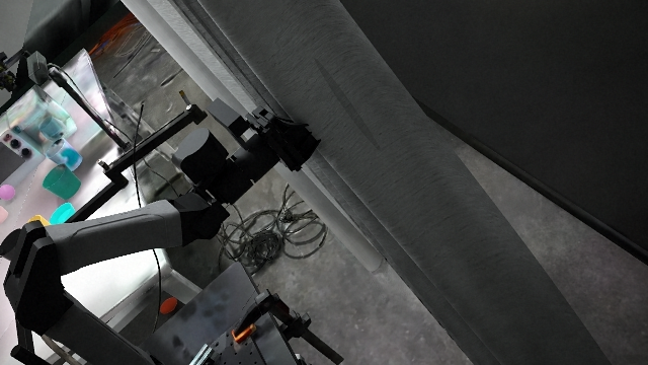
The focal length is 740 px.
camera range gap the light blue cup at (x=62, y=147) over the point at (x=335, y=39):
180 cm
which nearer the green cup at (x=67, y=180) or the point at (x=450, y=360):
The point at (x=450, y=360)
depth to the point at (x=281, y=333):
131 cm
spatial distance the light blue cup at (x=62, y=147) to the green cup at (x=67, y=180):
18 cm
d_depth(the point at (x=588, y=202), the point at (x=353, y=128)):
124 cm
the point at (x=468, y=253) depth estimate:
141 cm
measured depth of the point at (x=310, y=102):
114 cm
